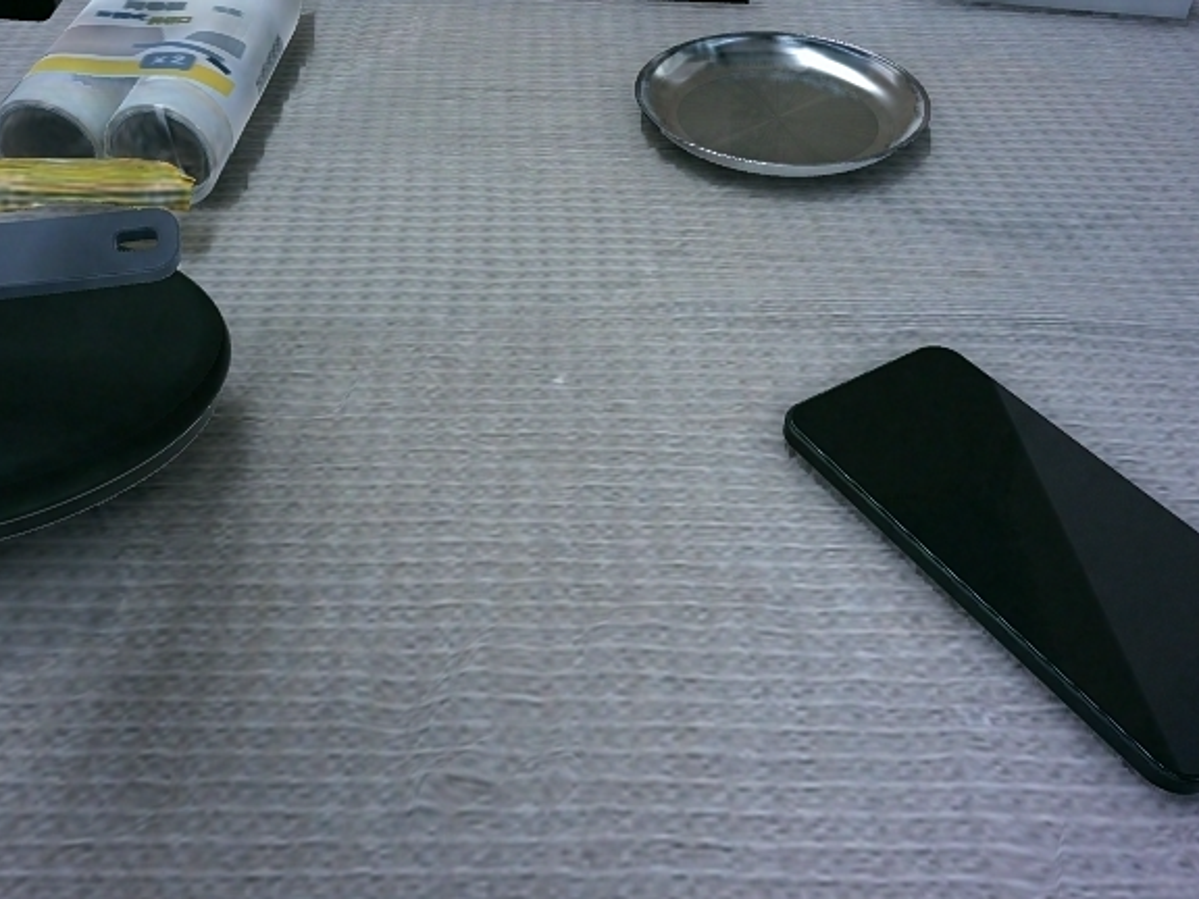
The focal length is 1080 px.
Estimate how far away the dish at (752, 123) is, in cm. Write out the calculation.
Real size: about 13.5 cm
Opposite edges: (639, 104), (930, 104)
Size in pixels = 930 - 639 = 291 px
Distance = focal length * real size / size in pixels = 1080 * 13.5 / 291 = 50.1 cm
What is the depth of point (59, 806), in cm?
26.5
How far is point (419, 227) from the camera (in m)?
0.451
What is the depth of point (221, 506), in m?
0.337
